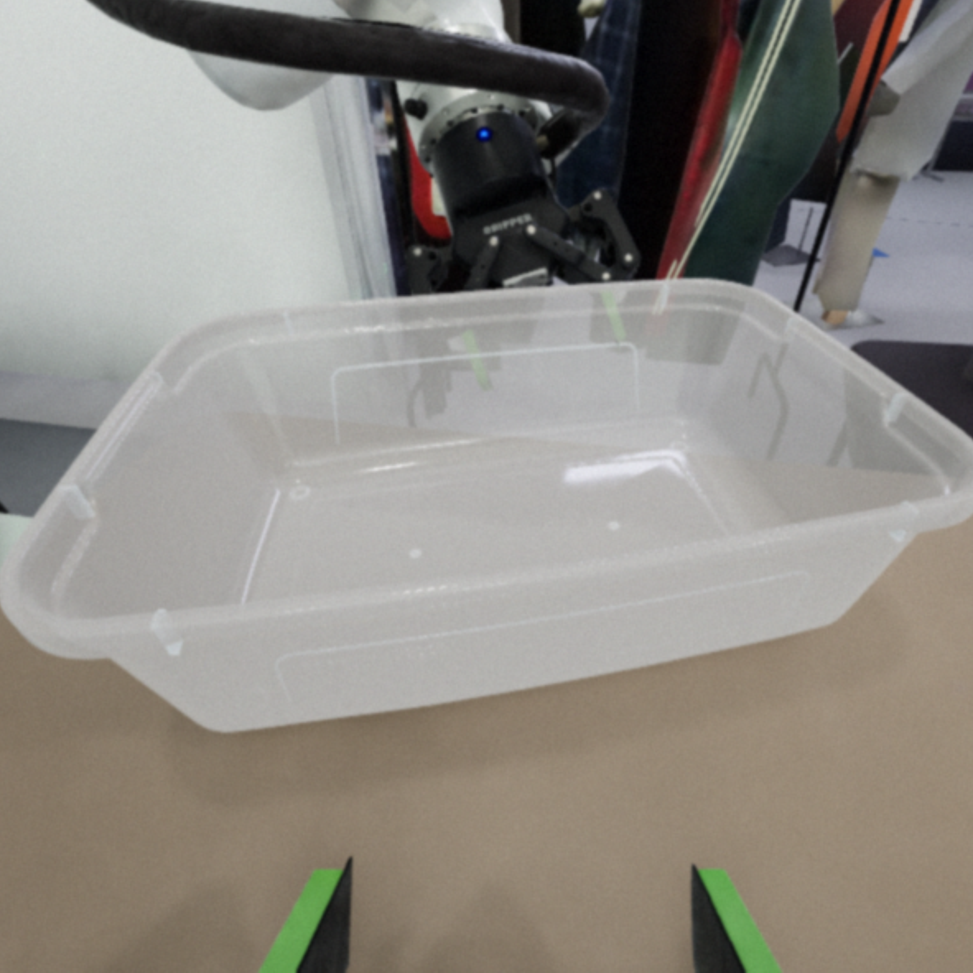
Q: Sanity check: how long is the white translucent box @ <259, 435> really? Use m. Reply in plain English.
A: Judging from the image, the white translucent box @ <259, 435> is about 0.338 m long.
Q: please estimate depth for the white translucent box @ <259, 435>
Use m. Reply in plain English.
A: The white translucent box @ <259, 435> is at a depth of 0.319 m.
